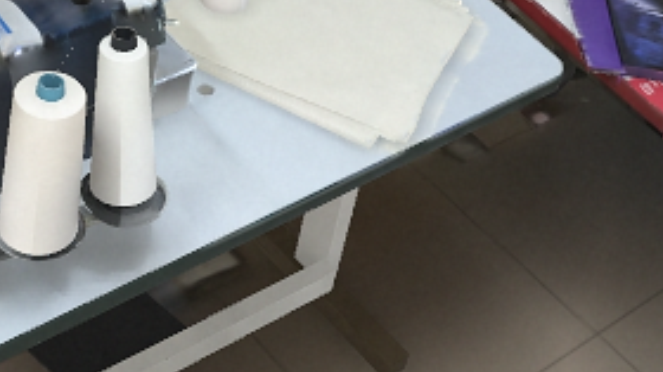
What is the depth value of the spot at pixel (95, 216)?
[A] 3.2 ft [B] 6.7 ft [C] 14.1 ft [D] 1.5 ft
[B] 6.7 ft
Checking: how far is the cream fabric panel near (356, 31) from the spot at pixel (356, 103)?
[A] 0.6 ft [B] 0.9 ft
[A] 0.6 ft
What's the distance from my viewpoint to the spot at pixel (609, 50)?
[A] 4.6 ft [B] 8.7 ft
[B] 8.7 ft
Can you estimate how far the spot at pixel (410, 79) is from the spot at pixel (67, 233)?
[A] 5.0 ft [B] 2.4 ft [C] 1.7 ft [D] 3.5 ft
[B] 2.4 ft
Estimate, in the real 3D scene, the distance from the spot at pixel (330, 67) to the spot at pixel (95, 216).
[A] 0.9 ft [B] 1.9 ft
[B] 1.9 ft
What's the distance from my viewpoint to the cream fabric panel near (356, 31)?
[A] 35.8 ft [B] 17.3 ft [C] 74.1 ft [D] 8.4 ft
[D] 8.4 ft
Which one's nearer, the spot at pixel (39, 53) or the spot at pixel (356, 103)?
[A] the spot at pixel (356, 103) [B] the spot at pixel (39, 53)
[B] the spot at pixel (39, 53)
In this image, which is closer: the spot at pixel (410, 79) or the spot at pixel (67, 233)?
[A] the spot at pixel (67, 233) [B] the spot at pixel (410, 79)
[A] the spot at pixel (67, 233)
